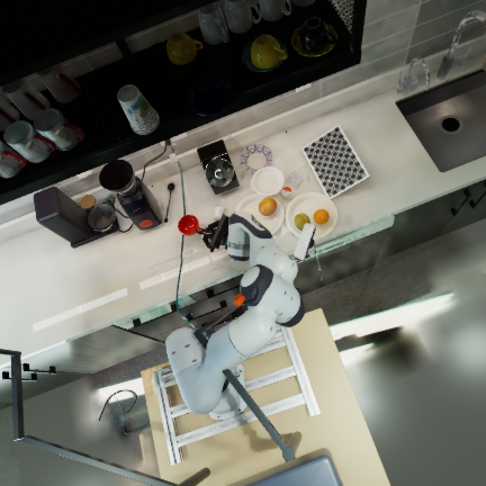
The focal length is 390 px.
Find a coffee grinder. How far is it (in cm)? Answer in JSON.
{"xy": [142, 195], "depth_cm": 164.8}
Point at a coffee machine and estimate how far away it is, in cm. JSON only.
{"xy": [65, 212], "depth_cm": 163.8}
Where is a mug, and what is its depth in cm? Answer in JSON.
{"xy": [2, 162], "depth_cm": 111.6}
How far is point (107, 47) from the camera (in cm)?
123.2
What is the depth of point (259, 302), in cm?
104.6
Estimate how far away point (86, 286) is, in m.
1.743
